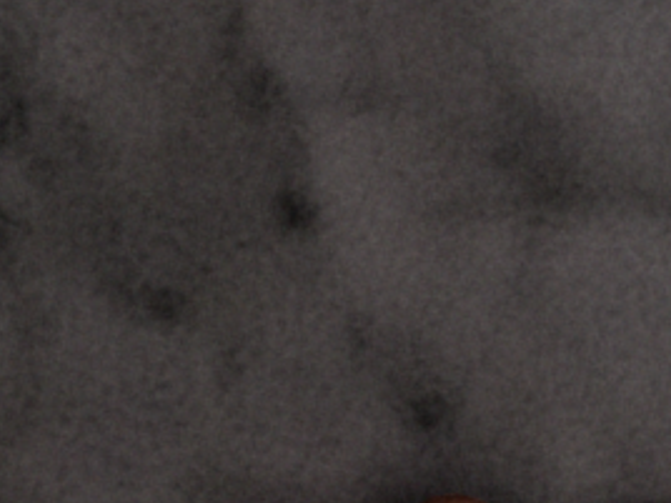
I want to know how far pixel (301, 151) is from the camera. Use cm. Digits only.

17.2

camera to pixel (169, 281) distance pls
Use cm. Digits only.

17.4

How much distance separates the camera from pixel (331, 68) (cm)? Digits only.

17.0

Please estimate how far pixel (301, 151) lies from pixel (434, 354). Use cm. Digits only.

2.0

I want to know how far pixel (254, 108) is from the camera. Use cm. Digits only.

17.0

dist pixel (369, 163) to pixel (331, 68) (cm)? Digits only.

0.8

